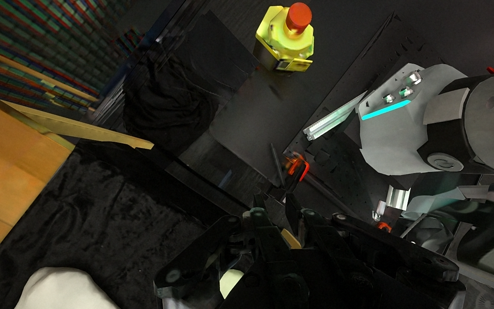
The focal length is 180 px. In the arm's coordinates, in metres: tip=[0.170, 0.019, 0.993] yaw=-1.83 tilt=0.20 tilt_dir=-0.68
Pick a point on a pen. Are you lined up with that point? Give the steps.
Pen: at (279, 168)
Spot straight below the gripper: (228, 167)
Offset right in the image ≈ 0.070 m
Offset up in the image ≈ 0.025 m
Image right, in the arm's axes = (cos(yaw), sin(yaw)) = (cos(-1.83), sin(-1.83)) = (-0.256, -0.967)
Image up, in the arm's axes = (-sin(yaw), cos(yaw)) = (0.967, -0.256)
Move = offset right · image right + offset up · image up = 0.070 · (-0.256, -0.967) + 0.025 · (0.967, -0.256) = (0.006, -0.074) m
Goal = tip + move = (0.170, 0.019) + (0.006, -0.074) = (0.176, -0.055) m
Distance to move = √(0.006² + (-0.074)²) = 0.074 m
Lined up (within 0.02 m)? 0.074 ≥ 0.02, so no
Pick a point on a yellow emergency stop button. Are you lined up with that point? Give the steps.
Yellow emergency stop button: at (281, 31)
Spot straight below the gripper: (228, 167)
Offset right in the image ≈ 0.055 m
Offset up in the image ≈ 0.262 m
Image right, in the arm's axes = (cos(yaw), sin(yaw)) = (cos(-1.83), sin(-1.83)) = (-0.256, -0.967)
Image up, in the arm's axes = (-sin(yaw), cos(yaw)) = (0.967, -0.256)
Move = offset right · image right + offset up · image up = 0.055 · (-0.256, -0.967) + 0.262 · (0.967, -0.256) = (0.239, -0.120) m
Goal = tip + move = (0.170, 0.019) + (0.239, -0.120) = (0.409, -0.101) m
Distance to move = √(0.239² + (-0.120)²) = 0.267 m
Lined up (within 0.02 m)? 0.267 ≥ 0.02, so no
